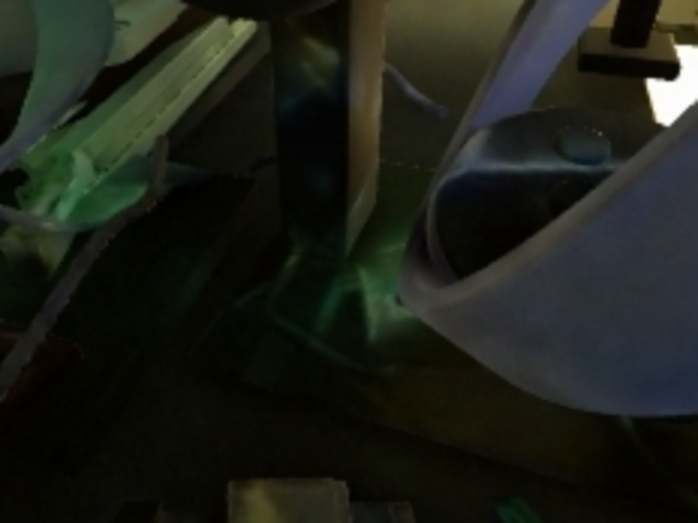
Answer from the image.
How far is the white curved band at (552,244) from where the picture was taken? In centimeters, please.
around 6.1 cm
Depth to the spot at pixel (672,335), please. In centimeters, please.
around 6.5 cm
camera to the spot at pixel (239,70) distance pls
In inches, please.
around 14.1 in
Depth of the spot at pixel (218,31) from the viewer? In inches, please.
around 12.9 in
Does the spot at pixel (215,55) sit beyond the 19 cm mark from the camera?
yes
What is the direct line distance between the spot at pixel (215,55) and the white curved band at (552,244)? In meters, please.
around 0.310 m
